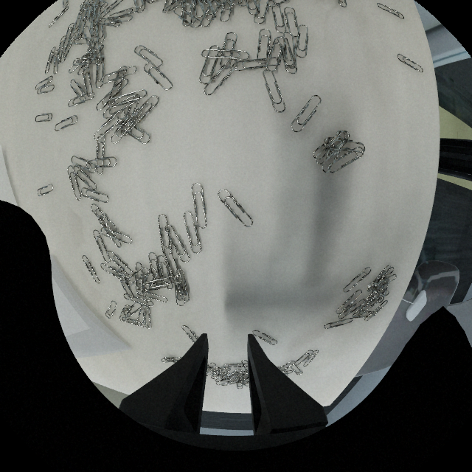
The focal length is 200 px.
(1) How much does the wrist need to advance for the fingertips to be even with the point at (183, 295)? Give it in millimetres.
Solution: approx. 29 mm
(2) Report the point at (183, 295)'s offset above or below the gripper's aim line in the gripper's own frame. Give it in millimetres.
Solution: 15 mm up
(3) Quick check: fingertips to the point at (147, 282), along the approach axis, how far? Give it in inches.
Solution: approx. 1.2 in
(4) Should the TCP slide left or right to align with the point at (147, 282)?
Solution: left
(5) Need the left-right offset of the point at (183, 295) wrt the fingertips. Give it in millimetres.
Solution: 34 mm left
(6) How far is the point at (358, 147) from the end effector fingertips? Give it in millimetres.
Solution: approx. 147 mm
